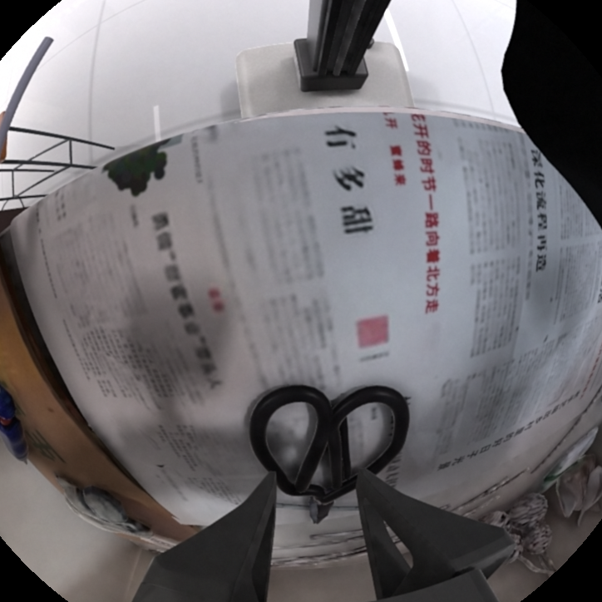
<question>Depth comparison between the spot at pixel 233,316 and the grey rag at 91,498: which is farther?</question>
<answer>The grey rag at 91,498</answer>
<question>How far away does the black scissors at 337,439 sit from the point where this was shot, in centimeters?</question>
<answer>12.2 centimeters</answer>
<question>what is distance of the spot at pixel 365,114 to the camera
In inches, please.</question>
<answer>3.2 inches</answer>
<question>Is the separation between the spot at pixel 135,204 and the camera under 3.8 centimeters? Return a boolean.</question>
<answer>False</answer>
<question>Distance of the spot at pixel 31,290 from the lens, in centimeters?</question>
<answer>9.5 centimeters</answer>
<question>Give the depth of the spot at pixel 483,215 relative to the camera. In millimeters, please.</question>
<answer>95 millimeters</answer>
